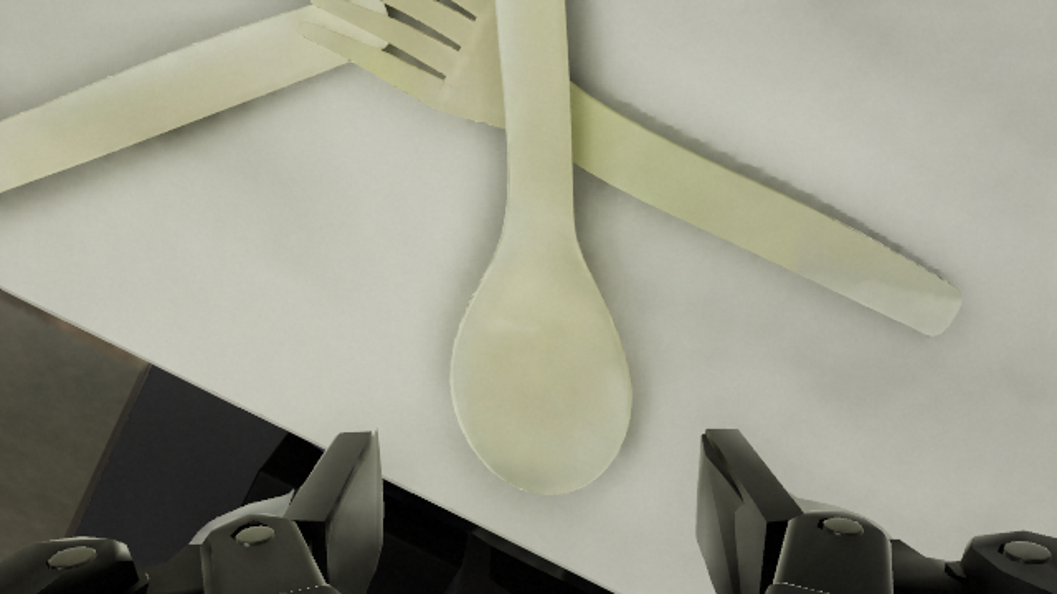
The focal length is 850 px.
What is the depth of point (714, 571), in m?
0.133
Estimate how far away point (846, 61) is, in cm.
17.2
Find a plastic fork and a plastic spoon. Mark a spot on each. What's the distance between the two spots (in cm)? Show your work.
Plastic fork: at (917, 291), depth ≈ 17.8 cm
Plastic spoon: at (545, 330), depth ≈ 18.3 cm
Difference in the image plane ≈ 7.8 cm
Depth difference = 18.3 − 17.8 = 0.5 cm
Distance = √(difference in the image plane² + depth difference²) = √(7.8² + 0.5²) = 7.8 cm
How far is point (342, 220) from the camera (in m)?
0.179
